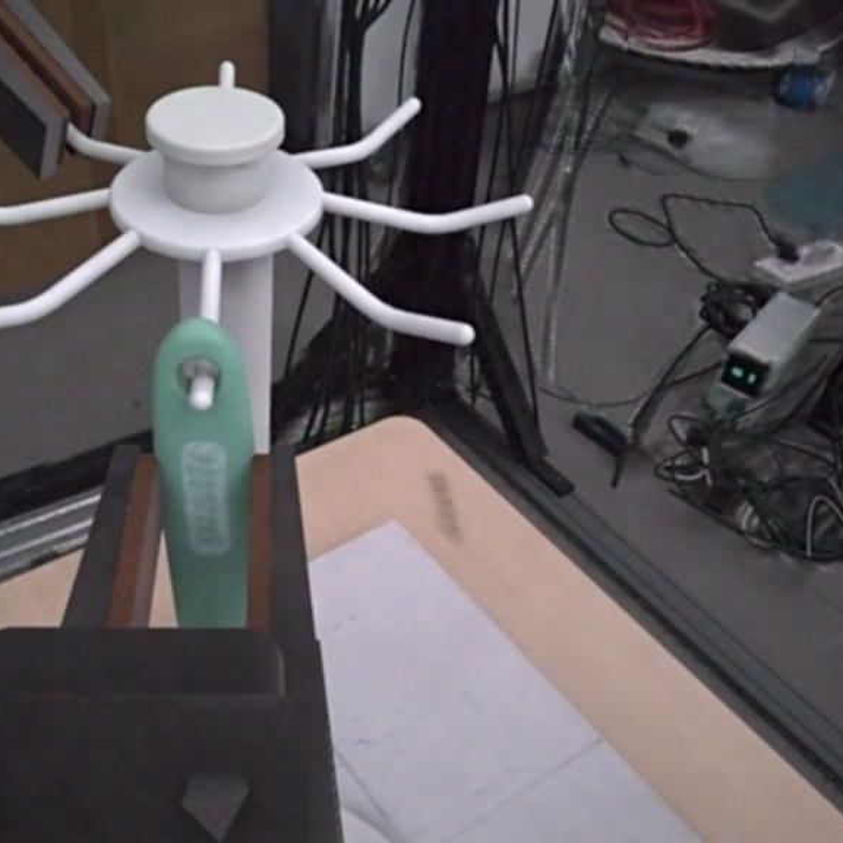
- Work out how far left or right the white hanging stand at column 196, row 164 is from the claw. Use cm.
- left: 0.2 cm
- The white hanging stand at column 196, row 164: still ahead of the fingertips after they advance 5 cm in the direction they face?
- no
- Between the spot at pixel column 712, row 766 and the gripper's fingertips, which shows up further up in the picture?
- the gripper's fingertips
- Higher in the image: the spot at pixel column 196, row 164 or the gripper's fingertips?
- the spot at pixel column 196, row 164
